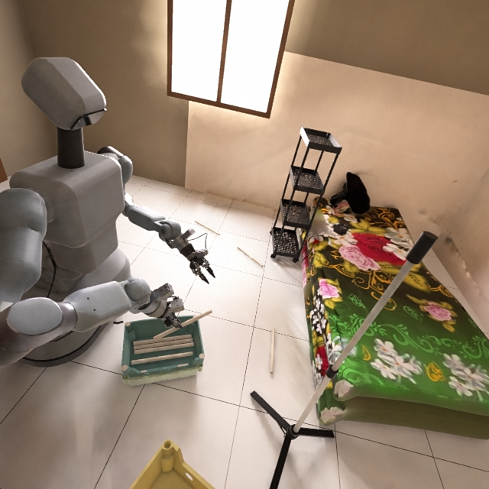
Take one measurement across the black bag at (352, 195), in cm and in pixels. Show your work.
Real size ≈ 25.6 cm
Endpoints: (343, 189), (370, 206)
Size in pixels = √((370 − 343)² + (206 − 189)²) = 32 px
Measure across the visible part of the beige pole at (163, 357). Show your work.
Real size ≈ 24.6 cm
Endpoints: (131, 362), (192, 353)
Size in pixels = √((192 − 131)² + (362 − 353)²) = 62 px
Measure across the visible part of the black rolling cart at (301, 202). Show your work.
Real size ≈ 87.0 cm
Endpoints: (285, 256), (323, 131)
Size in pixels = √((323 − 285)² + (256 − 131)²) = 131 px
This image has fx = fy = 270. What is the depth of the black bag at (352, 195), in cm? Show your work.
Depth = focal length × real size ÷ size in pixels = 270 × 25.6 ÷ 32 = 216.0 cm
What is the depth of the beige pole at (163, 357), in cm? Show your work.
Depth = focal length × real size ÷ size in pixels = 270 × 24.6 ÷ 62 = 107.1 cm
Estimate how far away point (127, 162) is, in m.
1.049
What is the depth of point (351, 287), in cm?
145.9
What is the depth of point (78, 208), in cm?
80.3
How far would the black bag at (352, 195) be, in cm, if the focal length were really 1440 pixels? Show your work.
Depth = focal length × real size ÷ size in pixels = 1440 × 25.6 ÷ 32 = 1152.0 cm
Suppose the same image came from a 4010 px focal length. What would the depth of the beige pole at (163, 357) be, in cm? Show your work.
Depth = focal length × real size ÷ size in pixels = 4010 × 24.6 ÷ 62 = 1591.1 cm
